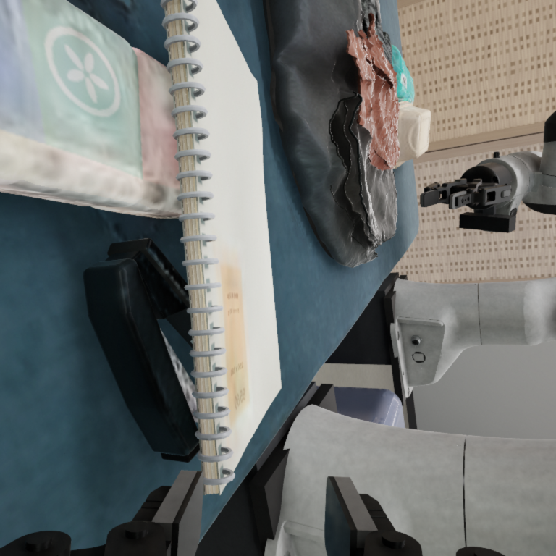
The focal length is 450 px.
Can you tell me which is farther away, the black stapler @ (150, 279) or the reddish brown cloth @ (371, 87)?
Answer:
The reddish brown cloth, by depth.
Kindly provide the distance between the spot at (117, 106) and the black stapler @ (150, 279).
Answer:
Roughly 8.0 cm.
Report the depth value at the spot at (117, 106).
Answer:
18.7 cm, roughly.
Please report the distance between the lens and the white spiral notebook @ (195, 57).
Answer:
It's about 21.0 cm away.
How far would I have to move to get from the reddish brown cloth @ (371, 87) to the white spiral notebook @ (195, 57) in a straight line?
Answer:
It's about 31.0 cm.
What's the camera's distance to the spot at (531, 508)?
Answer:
About 30.4 cm from the camera.
